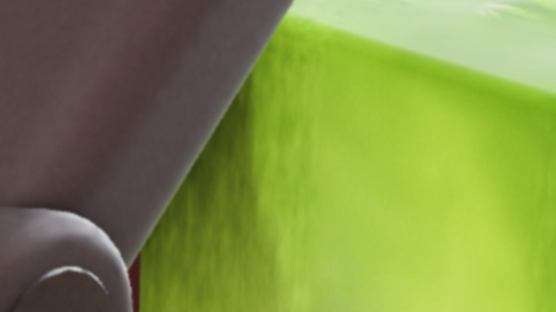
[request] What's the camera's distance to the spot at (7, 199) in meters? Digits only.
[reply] 2.23
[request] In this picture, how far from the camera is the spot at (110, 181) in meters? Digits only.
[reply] 2.26
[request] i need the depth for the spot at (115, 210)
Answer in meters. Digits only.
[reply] 2.27
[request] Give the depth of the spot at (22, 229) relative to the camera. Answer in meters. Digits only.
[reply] 2.21
